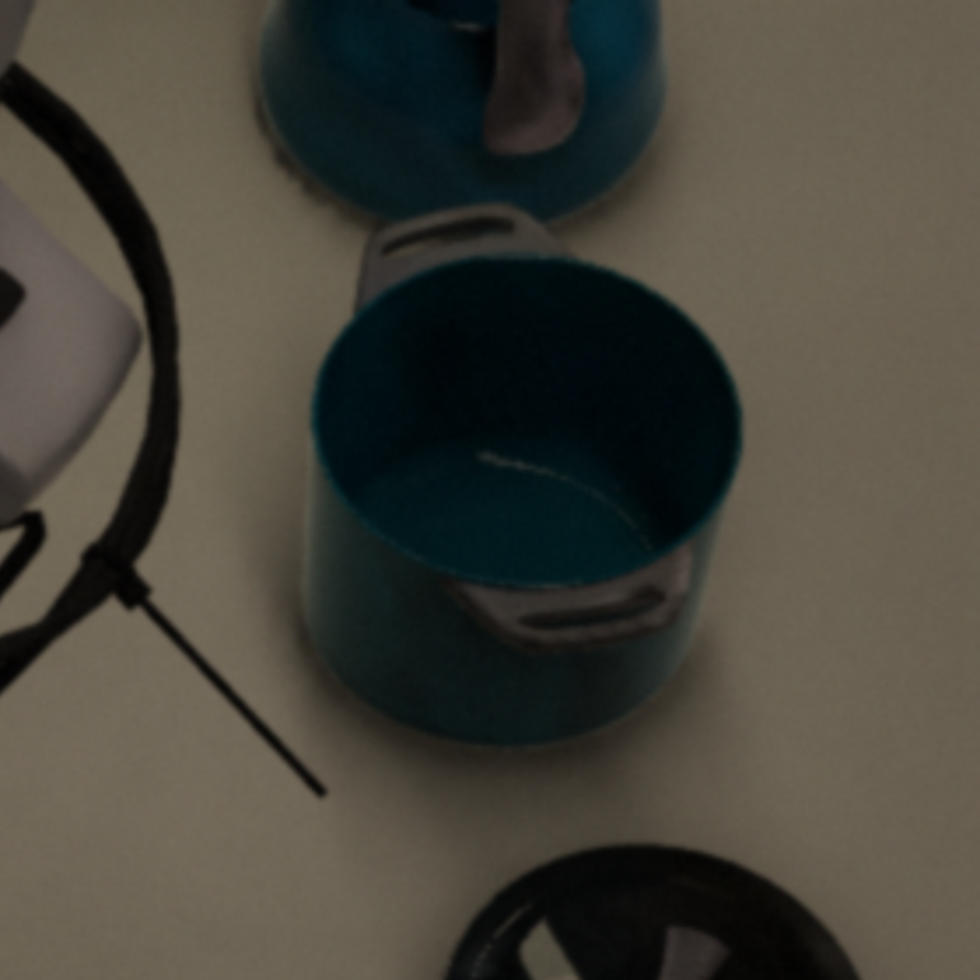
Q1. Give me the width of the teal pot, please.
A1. Just about 0.12 m.

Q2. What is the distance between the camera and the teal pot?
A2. Somewhere near 1.28 m.

